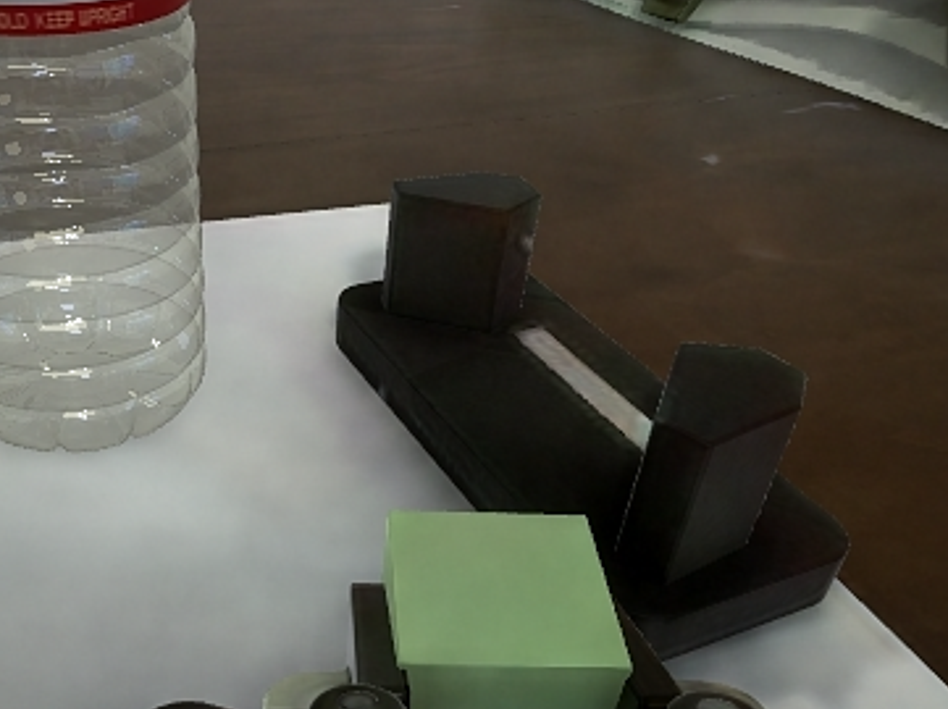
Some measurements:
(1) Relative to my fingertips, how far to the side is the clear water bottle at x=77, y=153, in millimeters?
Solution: Something like 71 millimeters left.
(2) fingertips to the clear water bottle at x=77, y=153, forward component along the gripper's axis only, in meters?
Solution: Approx. 0.047 meters.
